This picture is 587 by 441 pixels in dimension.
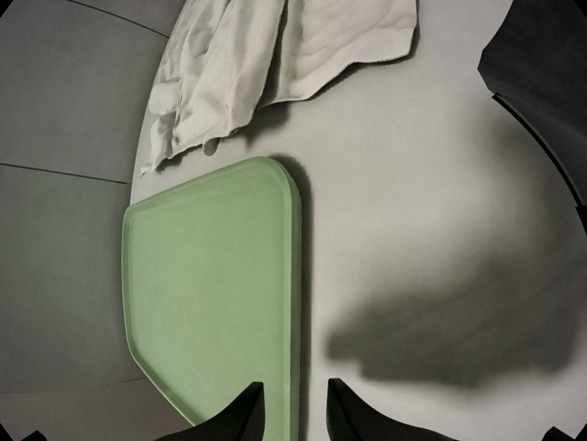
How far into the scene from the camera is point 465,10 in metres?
0.083

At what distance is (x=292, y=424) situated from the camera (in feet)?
0.381

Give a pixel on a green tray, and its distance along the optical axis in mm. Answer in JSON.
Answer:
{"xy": [227, 279], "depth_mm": 178}

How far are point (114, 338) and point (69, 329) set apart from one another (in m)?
0.094

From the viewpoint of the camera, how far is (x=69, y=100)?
0.285 m

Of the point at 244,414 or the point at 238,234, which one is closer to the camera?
the point at 244,414

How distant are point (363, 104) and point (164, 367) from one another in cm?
36.1

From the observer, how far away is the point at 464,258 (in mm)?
88

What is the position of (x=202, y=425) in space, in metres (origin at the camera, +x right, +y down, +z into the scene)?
(-0.027, 0.060, 0.051)

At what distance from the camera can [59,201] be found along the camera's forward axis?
288mm

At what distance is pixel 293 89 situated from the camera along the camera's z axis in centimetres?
15.1

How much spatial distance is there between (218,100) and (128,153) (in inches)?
12.48

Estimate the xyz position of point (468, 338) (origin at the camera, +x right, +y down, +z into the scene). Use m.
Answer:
(0.078, 0.053, 0.082)

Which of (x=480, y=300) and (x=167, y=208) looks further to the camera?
(x=167, y=208)

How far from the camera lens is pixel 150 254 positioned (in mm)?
286

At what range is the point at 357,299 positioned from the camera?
118 millimetres

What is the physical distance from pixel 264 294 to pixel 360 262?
6.8 centimetres

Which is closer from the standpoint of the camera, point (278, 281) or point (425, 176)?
point (425, 176)
